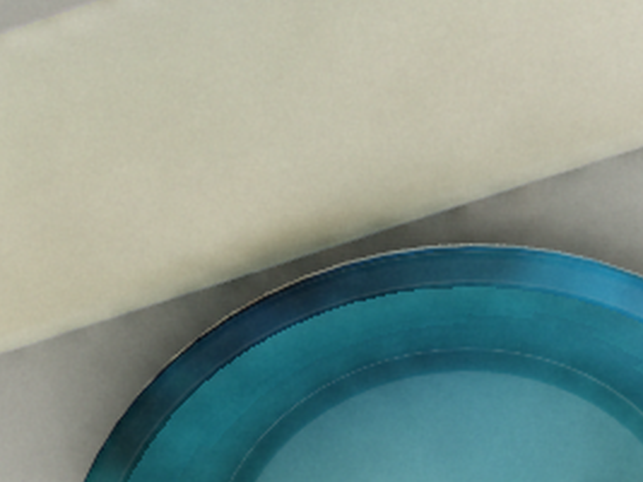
Operator: What's the camera's distance to the spot at pixel 413,227?
(A) 32.7 in (B) 15.0 in (C) 6.8 in (D) 71.7 in
Robot: C
Operator: How far apart, point to point, are the spot at pixel 492,203 and the spot at pixel 567,232?
Robot: 0.4 in
Operator: Please estimate how far the spot at pixel 379,275 lies from the spot at pixel 463,357.
(A) 0.8 in (B) 1.7 in (C) 3.5 in
Robot: A
Operator: Give me the range from the camera to the spot at pixel 492,203.
(A) 21.5 in (B) 38.2 in (C) 12.1 in (D) 6.8 in
Robot: D
Operator: From this vantage point, how far off is the spot at pixel 567,232?
(A) 4.3 in (B) 16.9 in (C) 10.7 in (D) 6.8 in
Robot: D
Operator: Estimate the camera's range to the spot at pixel 593,292.
(A) 13.4 in (B) 1.3 in (C) 6.2 in (D) 2.8 in
Robot: C
Operator: How far is the spot at pixel 593,292 to the spot at pixel 413,227?
(A) 1.1 in (B) 2.3 in (C) 0.5 in
Robot: A
